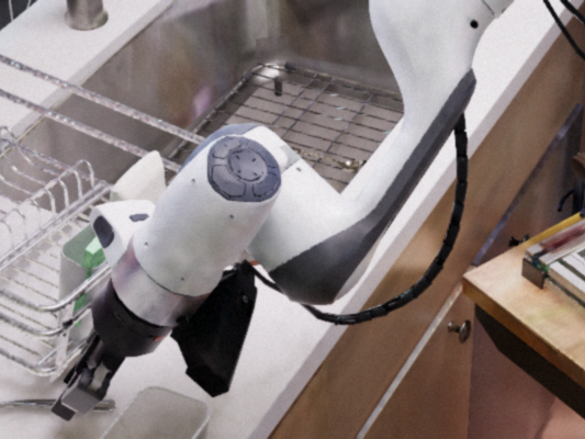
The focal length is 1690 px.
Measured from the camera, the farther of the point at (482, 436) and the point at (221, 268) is the point at (482, 436).
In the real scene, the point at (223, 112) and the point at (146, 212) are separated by 0.91 m, point to point.
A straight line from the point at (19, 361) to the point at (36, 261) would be 0.16 m long.
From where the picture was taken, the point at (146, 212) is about 1.56 m away.
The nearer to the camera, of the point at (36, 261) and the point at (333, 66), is the point at (36, 261).
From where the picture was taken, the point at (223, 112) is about 2.46 m away.
